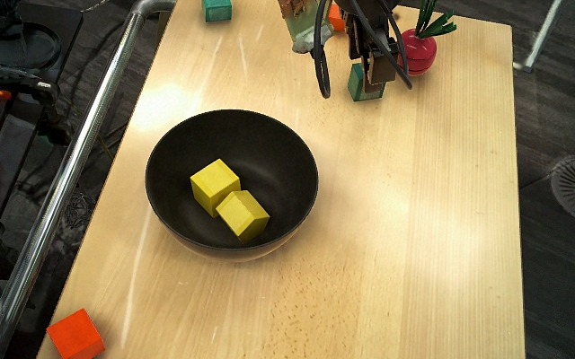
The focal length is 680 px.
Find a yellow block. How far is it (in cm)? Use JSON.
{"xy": [239, 207], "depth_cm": 67.9}
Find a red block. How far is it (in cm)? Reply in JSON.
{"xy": [75, 340], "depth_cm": 59.8}
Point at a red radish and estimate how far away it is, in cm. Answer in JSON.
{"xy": [418, 53], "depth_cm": 81.7}
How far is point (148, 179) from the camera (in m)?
0.662
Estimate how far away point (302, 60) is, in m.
0.860
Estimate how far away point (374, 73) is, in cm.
71.3
